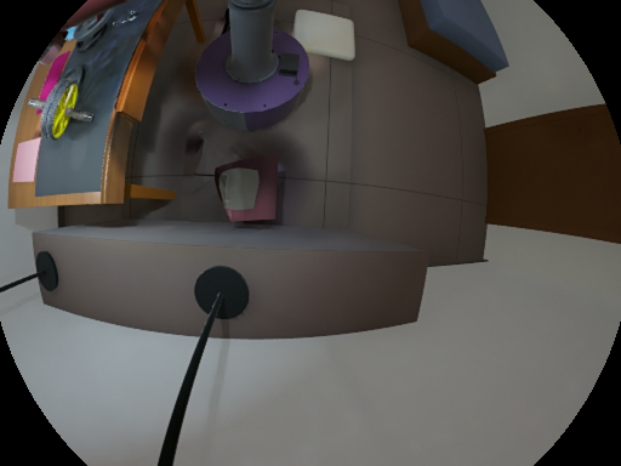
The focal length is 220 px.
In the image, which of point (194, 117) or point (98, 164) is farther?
point (194, 117)

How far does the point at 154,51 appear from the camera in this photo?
417 millimetres

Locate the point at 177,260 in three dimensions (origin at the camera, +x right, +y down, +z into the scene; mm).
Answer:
(-328, 67, 479)

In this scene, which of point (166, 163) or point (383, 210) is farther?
point (383, 210)

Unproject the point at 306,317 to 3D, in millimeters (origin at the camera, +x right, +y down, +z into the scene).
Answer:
(-11, 227, 569)

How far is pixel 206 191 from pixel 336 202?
2.469ft

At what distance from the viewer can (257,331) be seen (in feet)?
1.79

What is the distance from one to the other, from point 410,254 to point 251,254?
452 mm

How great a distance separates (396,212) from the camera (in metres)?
1.40

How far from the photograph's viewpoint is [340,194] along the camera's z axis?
1300mm

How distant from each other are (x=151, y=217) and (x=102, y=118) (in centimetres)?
83.1

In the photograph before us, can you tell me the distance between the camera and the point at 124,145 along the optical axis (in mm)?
456

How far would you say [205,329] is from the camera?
0.33 m

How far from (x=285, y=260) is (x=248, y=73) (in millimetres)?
838

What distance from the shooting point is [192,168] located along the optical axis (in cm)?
109.6

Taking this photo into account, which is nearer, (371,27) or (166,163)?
(166,163)

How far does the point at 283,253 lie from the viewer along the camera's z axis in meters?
0.54

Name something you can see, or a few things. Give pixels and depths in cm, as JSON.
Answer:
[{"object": "wooden furniture", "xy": [151, 57], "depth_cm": 41.4}, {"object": "grey cloth", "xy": [241, 183], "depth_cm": 76.5}, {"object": "ab roller", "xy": [90, 115], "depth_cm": 32.7}]
